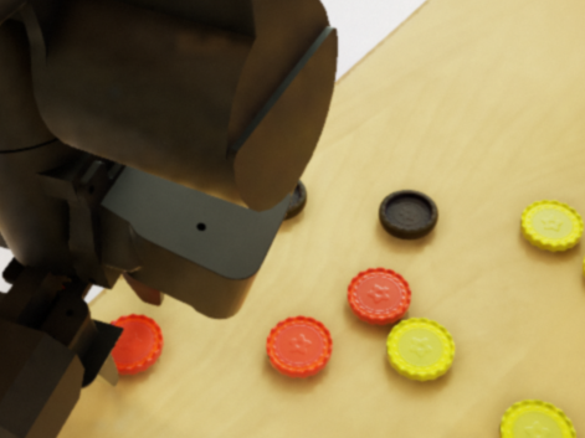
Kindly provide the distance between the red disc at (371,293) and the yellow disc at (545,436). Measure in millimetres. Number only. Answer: 105
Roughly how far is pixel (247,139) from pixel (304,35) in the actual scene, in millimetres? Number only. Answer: 35
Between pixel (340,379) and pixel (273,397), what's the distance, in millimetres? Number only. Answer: 33
